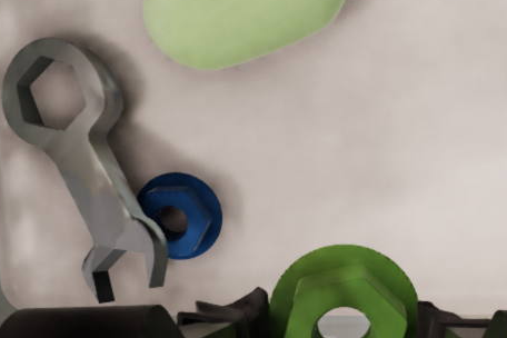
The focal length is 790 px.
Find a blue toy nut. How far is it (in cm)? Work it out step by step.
Pixel: (158, 192)
Opposite edges: (163, 174), (205, 251)
Size in the image = sqrt((205 - 163)^2 + (251 - 174)^2) = 88 px
Actual size ≈ 3.2 cm
Depth = focal length * actual size / size in the image = 790 * 3.2 / 88 = 28.7 cm
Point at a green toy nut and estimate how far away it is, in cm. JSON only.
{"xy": [315, 271], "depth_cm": 16.8}
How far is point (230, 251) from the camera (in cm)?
29.6
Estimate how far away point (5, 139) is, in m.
0.288
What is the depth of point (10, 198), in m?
0.293
